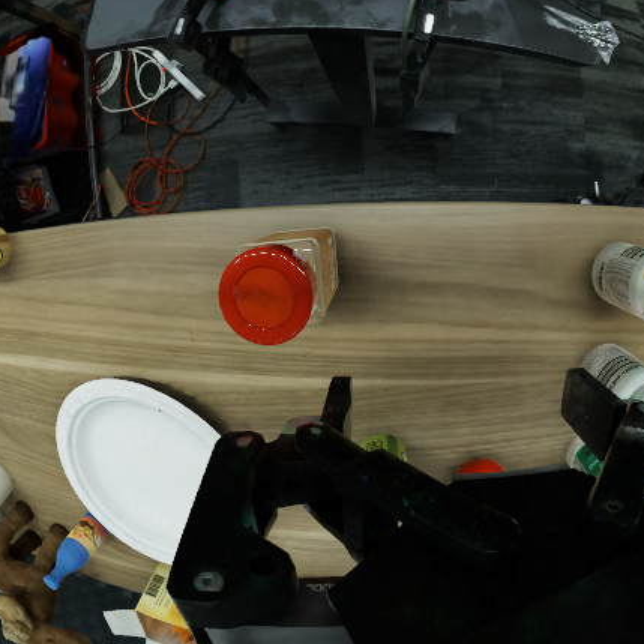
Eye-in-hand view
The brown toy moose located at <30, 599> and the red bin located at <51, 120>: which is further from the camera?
The red bin.
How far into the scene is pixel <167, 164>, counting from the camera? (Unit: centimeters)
133.3 centimeters.
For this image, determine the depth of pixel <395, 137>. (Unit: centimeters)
120.4 centimeters.
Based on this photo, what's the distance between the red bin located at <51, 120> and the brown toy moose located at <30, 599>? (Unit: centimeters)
129.7 centimeters.
